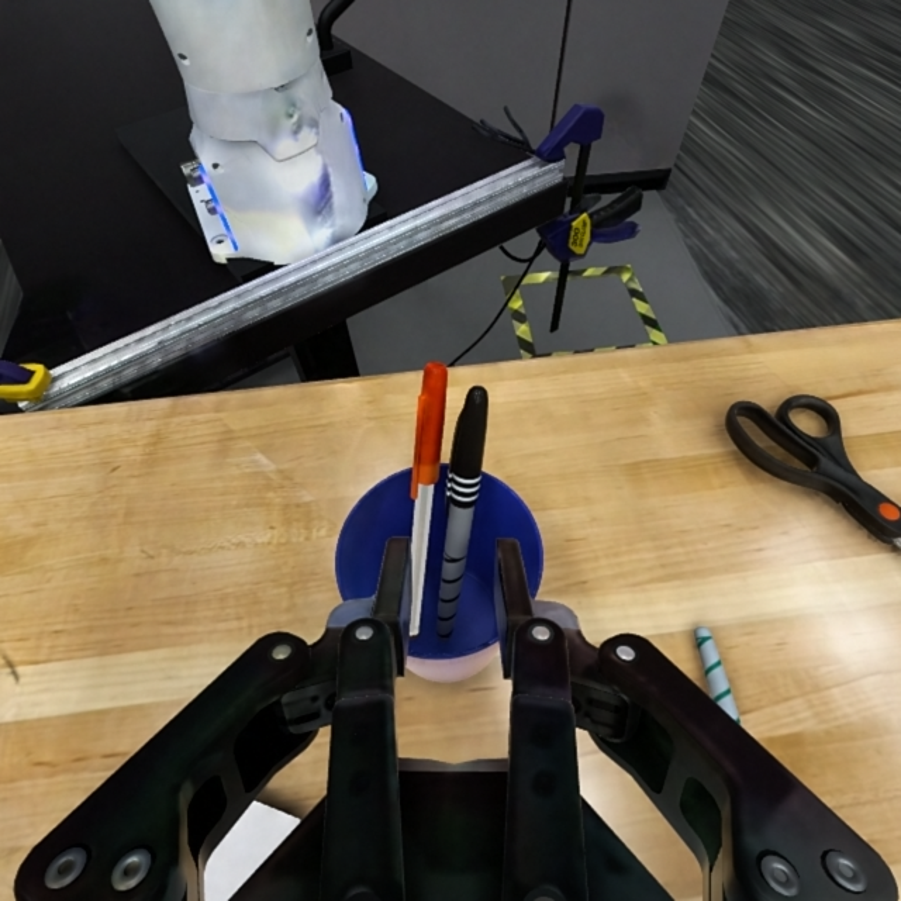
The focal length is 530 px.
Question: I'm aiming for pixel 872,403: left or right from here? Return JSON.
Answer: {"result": "right"}

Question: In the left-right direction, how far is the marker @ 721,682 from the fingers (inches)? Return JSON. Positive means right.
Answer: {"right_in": 5.1}

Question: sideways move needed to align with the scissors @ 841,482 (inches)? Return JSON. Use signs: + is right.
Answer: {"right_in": 8.9}

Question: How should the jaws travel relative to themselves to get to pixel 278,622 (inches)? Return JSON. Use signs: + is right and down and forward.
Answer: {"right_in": -3.7, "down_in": 4.0, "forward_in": 3.1}

